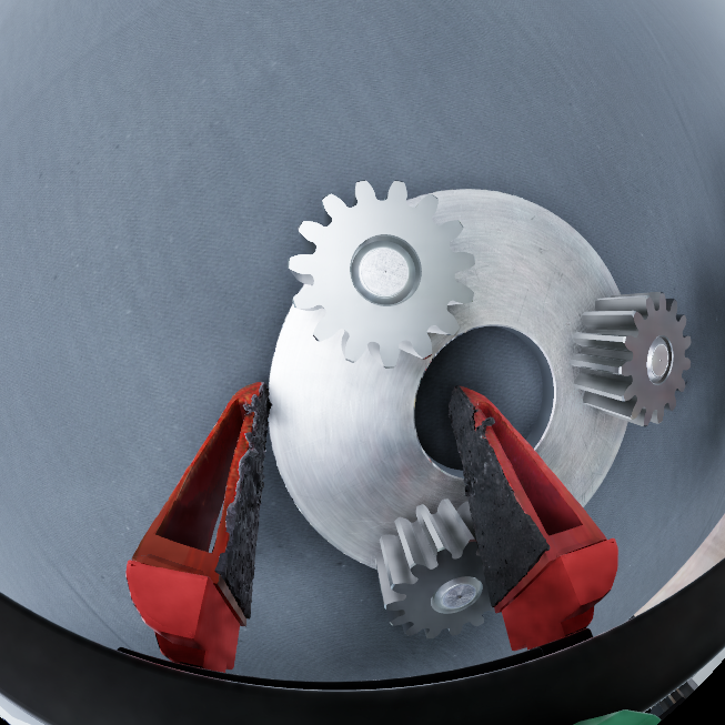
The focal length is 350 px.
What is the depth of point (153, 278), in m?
0.107
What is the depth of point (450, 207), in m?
0.100
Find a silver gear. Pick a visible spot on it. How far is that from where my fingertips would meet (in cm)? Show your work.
Where the fingertips would meet: pixel (363, 404), depth ~ 10.4 cm
Silver gear: pixel (436, 288), depth ~ 7.5 cm
Forward = object depth - fingertip depth = 7.5 - 10.4 = -2.9 cm
Right of the fingertips ~ 1.4 cm
Down from the fingertips ~ -3.2 cm
Straight-line distance = sqrt(forward**2 + right**2 + down**2) = sqrt((-2.9)**2 + 1.4**2 + (-3.2)**2) = 4.5 cm
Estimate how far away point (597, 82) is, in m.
0.108
